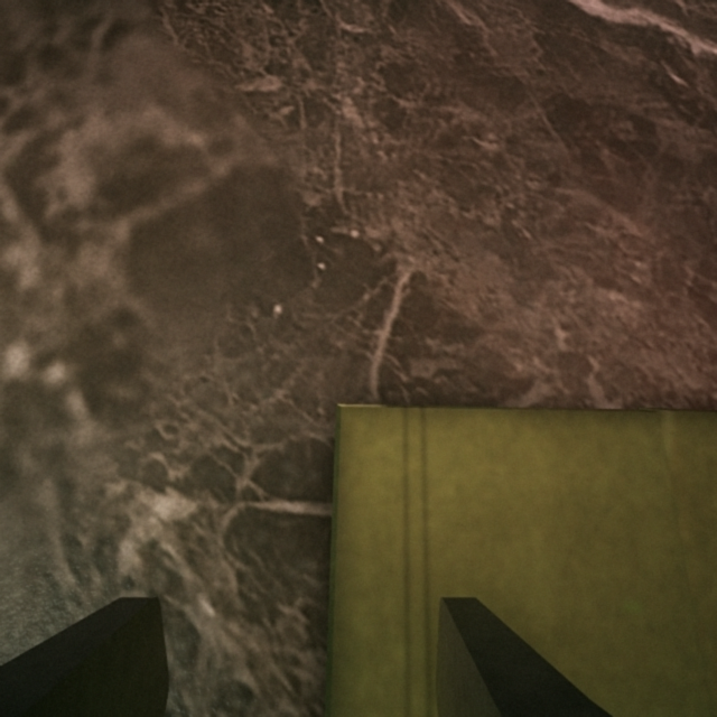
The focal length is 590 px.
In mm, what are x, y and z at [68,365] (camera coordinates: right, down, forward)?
(-68, 2, 138)

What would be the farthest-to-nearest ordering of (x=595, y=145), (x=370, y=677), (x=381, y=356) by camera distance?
1. (x=595, y=145)
2. (x=381, y=356)
3. (x=370, y=677)

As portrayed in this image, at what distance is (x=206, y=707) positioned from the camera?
111 millimetres

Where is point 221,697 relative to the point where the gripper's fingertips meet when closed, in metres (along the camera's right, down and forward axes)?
(-0.019, 0.028, 0.037)

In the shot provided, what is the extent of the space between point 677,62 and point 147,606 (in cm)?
19.4

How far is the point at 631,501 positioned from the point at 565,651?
32 millimetres

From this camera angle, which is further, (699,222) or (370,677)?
(699,222)

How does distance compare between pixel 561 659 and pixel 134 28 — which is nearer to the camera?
pixel 561 659

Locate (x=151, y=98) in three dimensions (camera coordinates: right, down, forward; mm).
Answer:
(-59, -75, 170)

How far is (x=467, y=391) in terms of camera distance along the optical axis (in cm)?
13.4

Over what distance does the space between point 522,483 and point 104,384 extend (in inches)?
3.75

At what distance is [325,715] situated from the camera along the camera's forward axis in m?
0.107

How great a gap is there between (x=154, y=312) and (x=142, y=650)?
3.60 inches

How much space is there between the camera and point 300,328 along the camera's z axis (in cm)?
14.1

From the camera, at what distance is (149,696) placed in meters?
0.069

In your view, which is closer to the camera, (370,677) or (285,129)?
(370,677)

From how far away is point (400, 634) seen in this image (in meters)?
0.110

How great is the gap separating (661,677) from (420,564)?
4.7 centimetres

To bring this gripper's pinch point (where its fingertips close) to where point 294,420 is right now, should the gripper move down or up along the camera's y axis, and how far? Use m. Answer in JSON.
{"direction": "up", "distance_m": 0.022}

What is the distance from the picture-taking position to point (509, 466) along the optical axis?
12.2 cm

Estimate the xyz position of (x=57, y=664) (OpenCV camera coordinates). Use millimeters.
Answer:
(-27, 27, 53)

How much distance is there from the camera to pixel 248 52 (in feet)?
0.579

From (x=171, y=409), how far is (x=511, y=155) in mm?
110

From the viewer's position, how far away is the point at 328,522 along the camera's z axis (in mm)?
124

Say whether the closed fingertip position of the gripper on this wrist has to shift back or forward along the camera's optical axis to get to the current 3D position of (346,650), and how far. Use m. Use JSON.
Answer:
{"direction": "forward", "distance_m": 0.035}

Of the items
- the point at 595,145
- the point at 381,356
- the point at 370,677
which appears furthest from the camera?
the point at 595,145

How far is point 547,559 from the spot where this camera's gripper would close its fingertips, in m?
0.060
